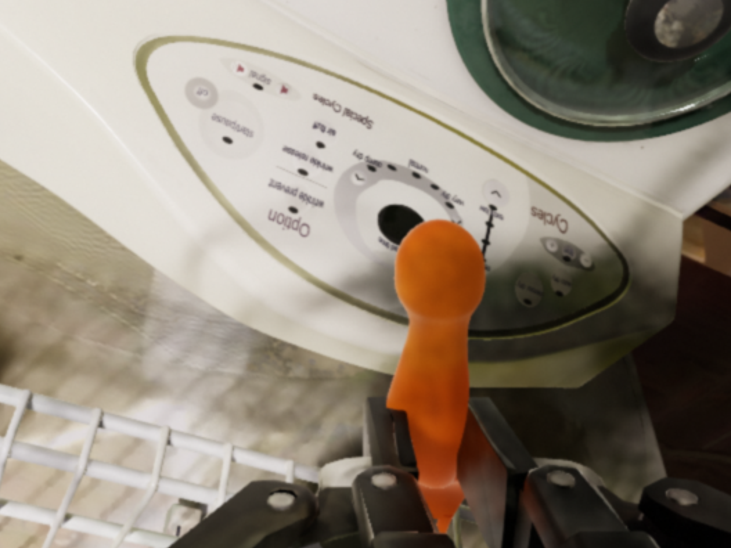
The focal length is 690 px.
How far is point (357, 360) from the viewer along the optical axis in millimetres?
438

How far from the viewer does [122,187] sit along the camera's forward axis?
0.379 m

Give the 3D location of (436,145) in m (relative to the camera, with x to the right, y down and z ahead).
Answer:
(0.045, -0.082, 0.455)

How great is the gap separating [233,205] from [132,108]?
7.4 cm

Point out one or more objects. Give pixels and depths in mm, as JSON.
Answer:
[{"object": "start button", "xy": [230, 119], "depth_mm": 392}]

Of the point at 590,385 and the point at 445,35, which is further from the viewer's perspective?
the point at 590,385

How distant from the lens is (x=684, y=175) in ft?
1.723

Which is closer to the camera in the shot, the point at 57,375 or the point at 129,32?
the point at 129,32

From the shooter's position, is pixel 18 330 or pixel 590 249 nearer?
pixel 590 249

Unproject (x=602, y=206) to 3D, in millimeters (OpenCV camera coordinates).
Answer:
(167, -47, 509)

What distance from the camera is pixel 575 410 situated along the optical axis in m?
0.879

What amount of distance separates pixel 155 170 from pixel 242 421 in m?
0.337

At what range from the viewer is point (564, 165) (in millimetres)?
504

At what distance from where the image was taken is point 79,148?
1.233 ft

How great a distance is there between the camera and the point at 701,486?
12.4cm

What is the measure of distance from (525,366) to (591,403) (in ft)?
1.535

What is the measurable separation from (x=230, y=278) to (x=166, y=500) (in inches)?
10.73

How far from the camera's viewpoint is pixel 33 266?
633 mm
